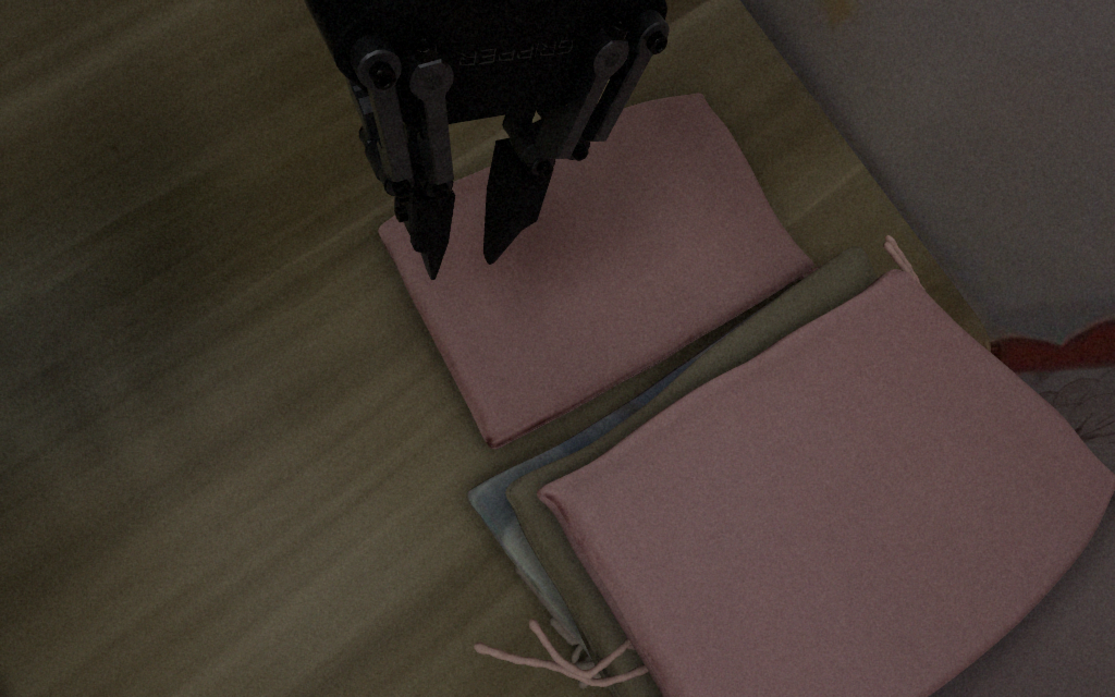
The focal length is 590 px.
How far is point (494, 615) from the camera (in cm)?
35.7
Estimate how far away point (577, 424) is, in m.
0.384
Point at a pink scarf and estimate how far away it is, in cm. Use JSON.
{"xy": [908, 564], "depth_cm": 26.9}
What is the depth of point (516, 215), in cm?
21.8
